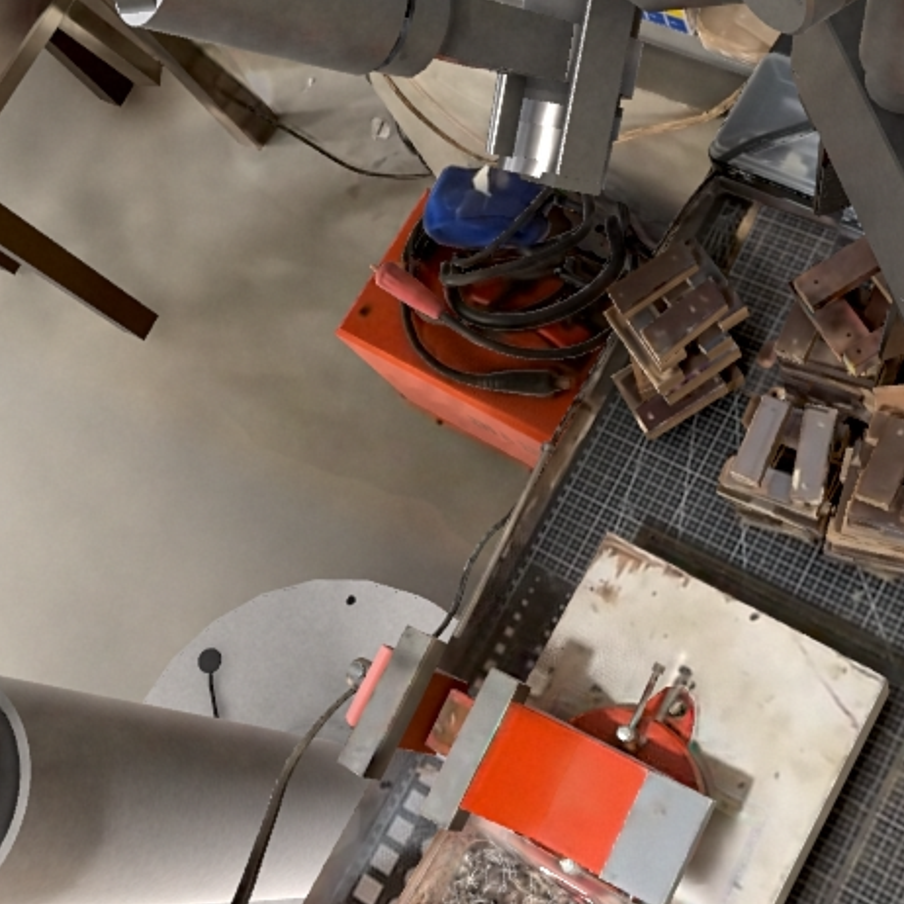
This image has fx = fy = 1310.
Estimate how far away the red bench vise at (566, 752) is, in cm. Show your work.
True size ≈ 14.2 cm
Edges: (467, 713), (711, 810)
Apparent size = √((711 − 467)² + (810 − 713)²) = 263 px
Depth = focal length × true size ÷ apparent size = 1310 × 14.2 ÷ 263 = 70.7 cm
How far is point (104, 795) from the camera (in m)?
0.895
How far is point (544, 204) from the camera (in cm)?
142.5
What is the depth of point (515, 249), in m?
1.428
